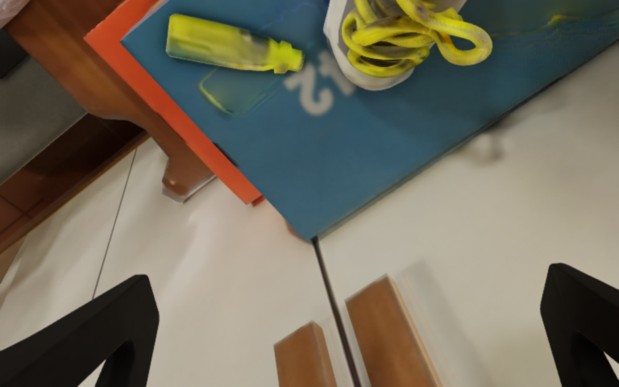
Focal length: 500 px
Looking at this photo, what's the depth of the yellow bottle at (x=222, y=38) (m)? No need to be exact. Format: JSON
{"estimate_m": 0.32}

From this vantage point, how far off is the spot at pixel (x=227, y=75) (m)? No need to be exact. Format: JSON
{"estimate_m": 0.34}

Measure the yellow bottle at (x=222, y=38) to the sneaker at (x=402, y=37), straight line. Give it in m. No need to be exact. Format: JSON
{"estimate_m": 0.12}

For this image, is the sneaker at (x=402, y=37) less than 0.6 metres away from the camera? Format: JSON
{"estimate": true}

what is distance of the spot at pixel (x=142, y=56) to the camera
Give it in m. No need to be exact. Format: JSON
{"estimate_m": 0.33}

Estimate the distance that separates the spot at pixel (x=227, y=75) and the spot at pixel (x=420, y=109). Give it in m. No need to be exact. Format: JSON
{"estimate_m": 0.15}

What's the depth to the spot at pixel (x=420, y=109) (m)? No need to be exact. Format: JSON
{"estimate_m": 0.39}

